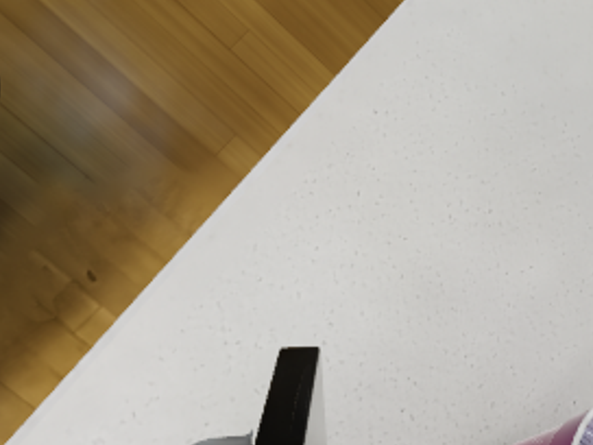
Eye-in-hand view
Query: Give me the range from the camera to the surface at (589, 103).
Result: 636 mm
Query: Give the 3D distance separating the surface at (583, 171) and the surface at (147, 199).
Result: 920 mm
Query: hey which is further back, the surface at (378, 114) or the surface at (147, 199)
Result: the surface at (147, 199)
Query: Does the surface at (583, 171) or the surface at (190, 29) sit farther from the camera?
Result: the surface at (190, 29)
